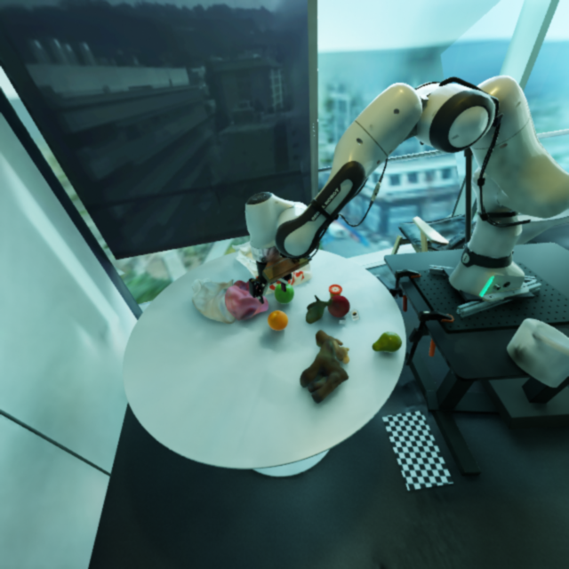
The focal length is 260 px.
Operator: Which of the chequered board at (419, 449) and the green pear at (391, 345) is the camera farther from?
Robot: the chequered board
Operator: How far is the cloth at (212, 305) from me, looking through this camera? Measure in centimetres.
Robot: 96.8 cm
Operator: the depth at the white rounded block at (548, 360)? Measure in centimetres.
Robot: 60.8 cm
